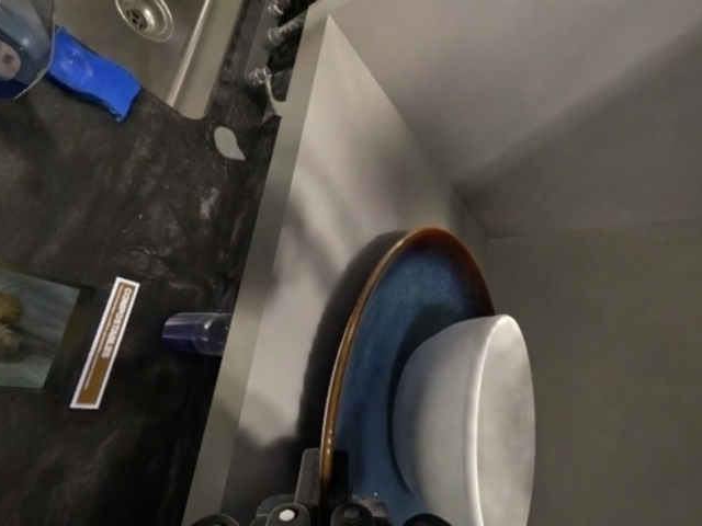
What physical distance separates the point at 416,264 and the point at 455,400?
0.084 metres

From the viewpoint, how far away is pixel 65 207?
0.483 meters

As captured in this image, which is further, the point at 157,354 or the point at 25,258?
the point at 157,354

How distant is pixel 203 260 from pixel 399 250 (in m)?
0.558

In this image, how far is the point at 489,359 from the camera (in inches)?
9.39

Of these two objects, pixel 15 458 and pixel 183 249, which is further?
pixel 183 249

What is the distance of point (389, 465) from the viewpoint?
0.620ft

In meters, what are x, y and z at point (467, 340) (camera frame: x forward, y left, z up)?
(0.174, -0.056, -0.037)

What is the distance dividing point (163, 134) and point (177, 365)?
391mm

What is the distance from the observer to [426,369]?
17.6 cm

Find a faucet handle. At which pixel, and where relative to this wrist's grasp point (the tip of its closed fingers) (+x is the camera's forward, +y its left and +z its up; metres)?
(272,104), offset (0.581, 0.149, 0.406)

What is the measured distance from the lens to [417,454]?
163 millimetres

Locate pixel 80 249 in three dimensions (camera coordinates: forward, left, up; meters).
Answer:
(0.494, 0.376, 0.019)

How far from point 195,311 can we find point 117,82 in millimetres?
376

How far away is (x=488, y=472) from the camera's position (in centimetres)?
22.3

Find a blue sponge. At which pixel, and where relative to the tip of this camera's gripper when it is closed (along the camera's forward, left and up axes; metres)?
[76, 61], offset (0.341, 0.367, 0.361)

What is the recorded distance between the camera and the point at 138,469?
0.534 meters

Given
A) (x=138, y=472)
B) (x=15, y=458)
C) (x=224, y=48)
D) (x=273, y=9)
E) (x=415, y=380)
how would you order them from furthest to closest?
1. (x=273, y=9)
2. (x=224, y=48)
3. (x=138, y=472)
4. (x=15, y=458)
5. (x=415, y=380)

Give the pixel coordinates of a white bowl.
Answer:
(446, 447)

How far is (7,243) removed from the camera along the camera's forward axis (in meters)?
0.432
